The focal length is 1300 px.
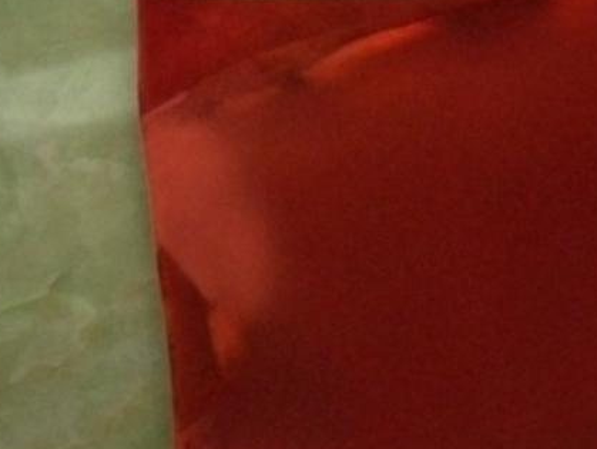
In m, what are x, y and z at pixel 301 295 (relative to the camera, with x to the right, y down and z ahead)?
(0.001, 0.026, 0.478)

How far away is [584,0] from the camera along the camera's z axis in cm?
49.7

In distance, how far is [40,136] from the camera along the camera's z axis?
535mm

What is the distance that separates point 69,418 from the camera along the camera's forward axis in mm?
501

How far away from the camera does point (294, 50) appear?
20.11 inches

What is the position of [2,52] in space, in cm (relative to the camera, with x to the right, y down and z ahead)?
(-12.2, -7.1, 54.6)

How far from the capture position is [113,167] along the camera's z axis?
528mm

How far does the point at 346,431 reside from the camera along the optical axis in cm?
46.5

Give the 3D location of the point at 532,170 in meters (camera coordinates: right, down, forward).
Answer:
(0.087, -0.020, 0.478)

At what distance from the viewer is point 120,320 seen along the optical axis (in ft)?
1.674

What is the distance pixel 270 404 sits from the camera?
472 mm

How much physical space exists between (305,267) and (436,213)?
2.06 inches

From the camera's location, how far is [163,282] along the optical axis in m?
0.493
